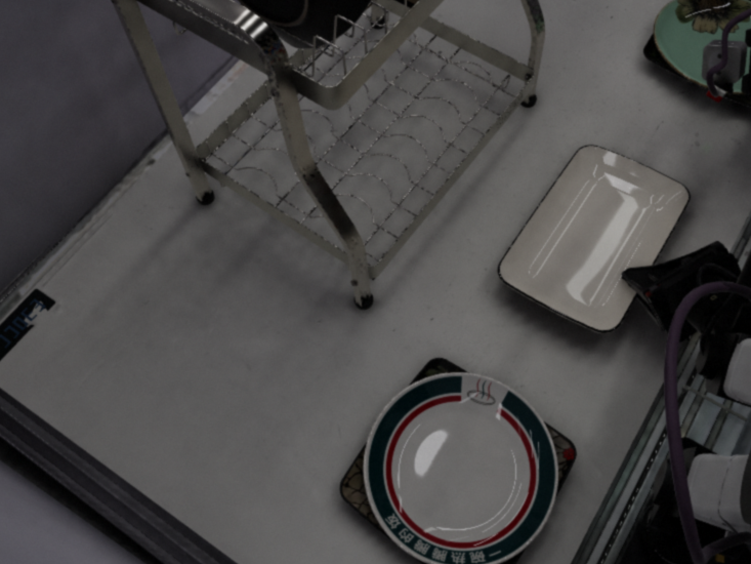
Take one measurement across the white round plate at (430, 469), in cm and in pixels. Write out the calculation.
Real span ≈ 20.4 cm
Edge pixels: (363, 471), (558, 471)
Span in pixels = 558 − 363 = 195 px
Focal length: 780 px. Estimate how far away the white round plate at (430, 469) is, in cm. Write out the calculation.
Distance = focal length × real span ÷ span in pixels = 780 × 20.4 ÷ 195 = 81.6 cm
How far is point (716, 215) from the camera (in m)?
1.00
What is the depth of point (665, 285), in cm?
83.3
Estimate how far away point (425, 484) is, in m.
0.83
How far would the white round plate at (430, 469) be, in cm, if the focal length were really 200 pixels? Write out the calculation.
Distance = focal length × real span ÷ span in pixels = 200 × 20.4 ÷ 195 = 20.9 cm
